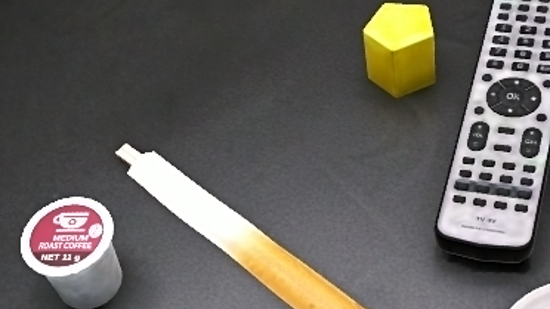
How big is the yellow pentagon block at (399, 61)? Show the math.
True size ≈ 5.3 cm
Edge pixels: (397, 4), (401, 95)
Size in pixels = √((401 - 397)² + (95 - 4)²) = 91 px
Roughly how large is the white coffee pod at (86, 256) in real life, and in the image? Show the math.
True size ≈ 6.0 cm
Edge pixels: (40, 210), (118, 288)
Size in pixels = √((118 - 40)² + (288 - 210)²) = 110 px
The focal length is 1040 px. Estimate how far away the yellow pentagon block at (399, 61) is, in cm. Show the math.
Distance from the camera = focal length · true size / size in pixels = 1040 · 5.3 / 91 = 60.6 cm
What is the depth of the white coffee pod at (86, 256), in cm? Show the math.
Distance from the camera = focal length · true size / size in pixels = 1040 · 6.0 / 110 = 56.7 cm
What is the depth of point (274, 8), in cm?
68.9
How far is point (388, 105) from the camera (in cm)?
61.6
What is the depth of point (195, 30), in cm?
69.2
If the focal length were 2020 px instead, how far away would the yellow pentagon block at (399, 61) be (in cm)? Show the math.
Distance from the camera = focal length · true size / size in pixels = 2020 · 5.3 / 91 = 117.6 cm
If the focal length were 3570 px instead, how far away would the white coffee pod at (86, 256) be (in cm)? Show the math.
Distance from the camera = focal length · true size / size in pixels = 3570 · 6.0 / 110 = 194.7 cm
